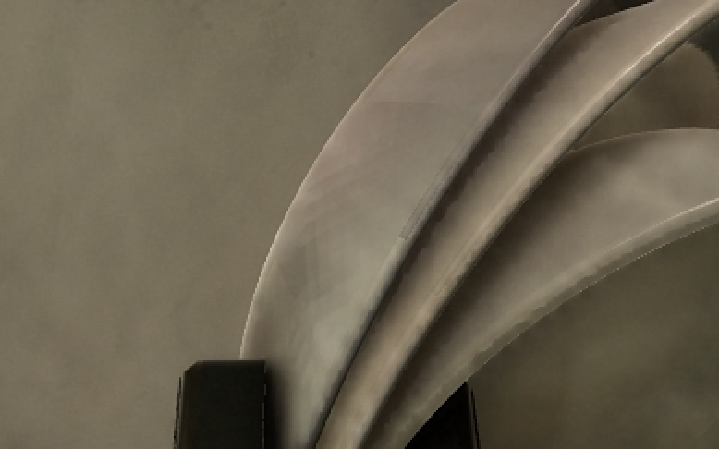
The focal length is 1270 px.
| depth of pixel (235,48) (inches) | 19.6 |
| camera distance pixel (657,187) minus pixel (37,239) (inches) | -13.7 |
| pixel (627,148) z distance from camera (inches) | 4.2 |
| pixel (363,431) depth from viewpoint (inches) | 3.7 |
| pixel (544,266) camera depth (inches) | 3.7 |
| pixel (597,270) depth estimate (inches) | 3.6 |
